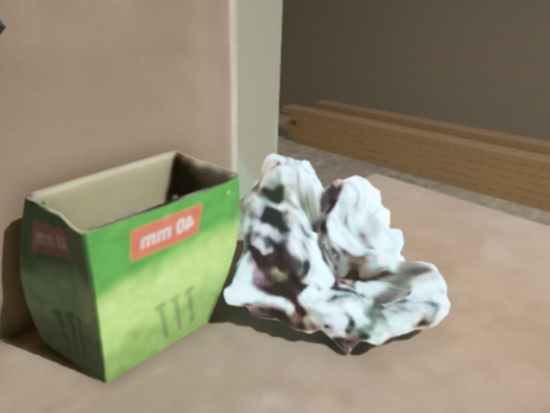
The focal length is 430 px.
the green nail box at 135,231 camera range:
16 cm
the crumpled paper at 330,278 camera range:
21 cm
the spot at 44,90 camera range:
18 cm
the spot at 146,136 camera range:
23 cm
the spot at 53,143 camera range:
19 cm
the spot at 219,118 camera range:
26 cm
